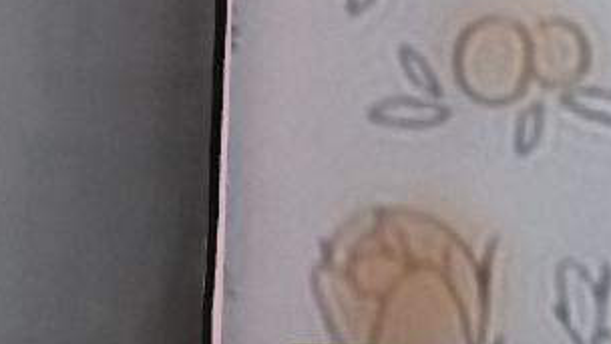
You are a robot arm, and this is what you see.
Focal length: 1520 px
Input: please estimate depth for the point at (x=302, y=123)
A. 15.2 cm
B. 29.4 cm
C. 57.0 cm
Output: A.
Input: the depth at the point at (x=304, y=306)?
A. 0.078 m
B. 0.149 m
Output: B.
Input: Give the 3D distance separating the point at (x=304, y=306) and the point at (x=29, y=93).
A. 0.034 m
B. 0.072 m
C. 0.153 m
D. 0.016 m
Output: A.
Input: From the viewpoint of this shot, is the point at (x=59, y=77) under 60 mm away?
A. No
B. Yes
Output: A.
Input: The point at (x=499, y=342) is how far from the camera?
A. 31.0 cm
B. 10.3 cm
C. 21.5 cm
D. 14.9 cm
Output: D.
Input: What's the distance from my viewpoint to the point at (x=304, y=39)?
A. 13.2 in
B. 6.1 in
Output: B.
